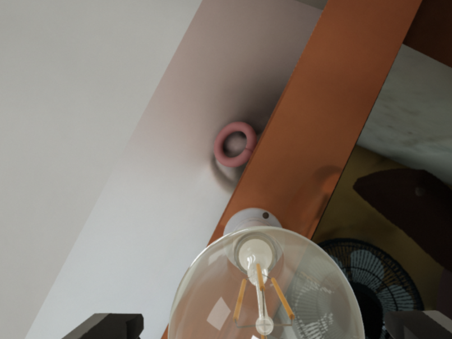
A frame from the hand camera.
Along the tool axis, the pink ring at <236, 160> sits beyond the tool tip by 0.21 m.
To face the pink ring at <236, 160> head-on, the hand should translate 0.03 m left and 0.08 m up.
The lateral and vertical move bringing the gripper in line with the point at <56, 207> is 0.27 m left and 0.02 m up.
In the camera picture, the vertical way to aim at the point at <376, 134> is up.
